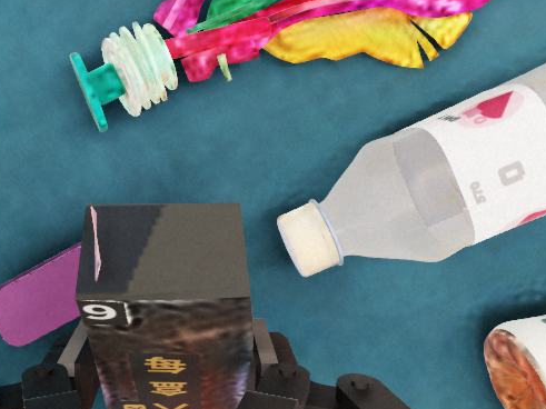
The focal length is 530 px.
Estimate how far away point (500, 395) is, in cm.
28.1
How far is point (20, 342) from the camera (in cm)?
25.6
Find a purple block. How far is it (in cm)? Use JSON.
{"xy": [23, 308], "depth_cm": 25.5}
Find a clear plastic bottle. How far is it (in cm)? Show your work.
Location: (479, 176)
Edge pixels: (425, 118), (480, 242)
Size in pixels = √((480 − 425)² + (242 − 118)²) = 136 px
Real size ≈ 6.0 cm
Depth = focal length × real size / size in pixels = 530 × 6.0 / 136 = 23.4 cm
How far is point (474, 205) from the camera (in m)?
0.227
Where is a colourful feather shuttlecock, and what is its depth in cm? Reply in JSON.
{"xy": [307, 39], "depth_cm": 26.9}
